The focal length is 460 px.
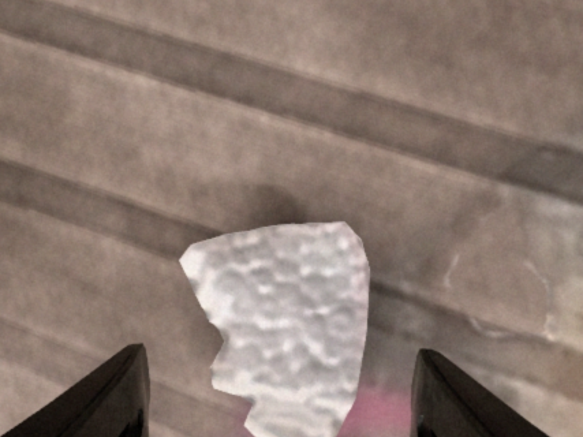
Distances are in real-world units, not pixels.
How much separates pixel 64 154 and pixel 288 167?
61 mm

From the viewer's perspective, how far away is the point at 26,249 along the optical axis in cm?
12.7

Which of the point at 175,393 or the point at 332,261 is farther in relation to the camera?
the point at 175,393

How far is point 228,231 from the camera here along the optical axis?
0.390ft

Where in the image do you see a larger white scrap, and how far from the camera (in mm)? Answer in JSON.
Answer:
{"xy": [303, 312], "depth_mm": 103}

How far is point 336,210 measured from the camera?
0.377 ft

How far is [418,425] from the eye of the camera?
89 mm

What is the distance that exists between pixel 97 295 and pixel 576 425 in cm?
12.4

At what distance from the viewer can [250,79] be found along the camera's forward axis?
0.113 meters

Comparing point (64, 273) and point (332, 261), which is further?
point (64, 273)

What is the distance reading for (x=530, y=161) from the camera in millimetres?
108

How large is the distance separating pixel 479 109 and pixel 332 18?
0.134 feet

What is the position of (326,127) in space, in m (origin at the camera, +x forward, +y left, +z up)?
(0.112, -0.009, 0.023)

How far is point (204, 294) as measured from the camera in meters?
0.101

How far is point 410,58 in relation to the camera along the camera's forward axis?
10.7 cm

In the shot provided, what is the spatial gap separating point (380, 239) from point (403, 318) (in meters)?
0.020

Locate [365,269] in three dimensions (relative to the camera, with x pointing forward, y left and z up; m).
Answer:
(0.104, -0.016, -0.011)
